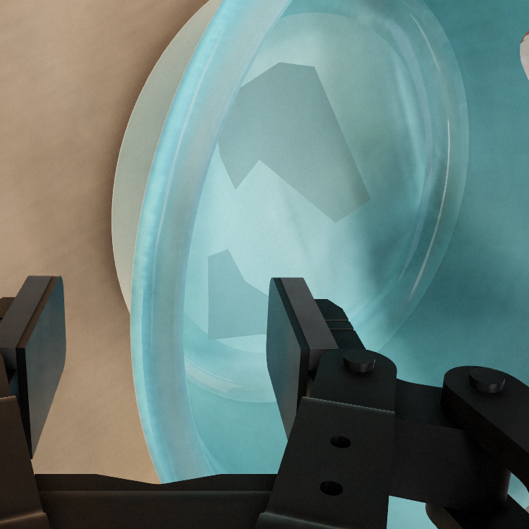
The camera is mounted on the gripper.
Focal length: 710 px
offset from gripper axis to the spot at pixel [242, 45] (inches; positive means right and up): +0.6, +2.3
offset from gripper axis to the spot at pixel [210, 39] (inches; use signs: + is right and up): +0.4, +2.3
measured depth of the spot at pixel [210, 39] (inches): 5.7
the spot at pixel [242, 45] forward distance from tips along the tool axis (inches): 0.4
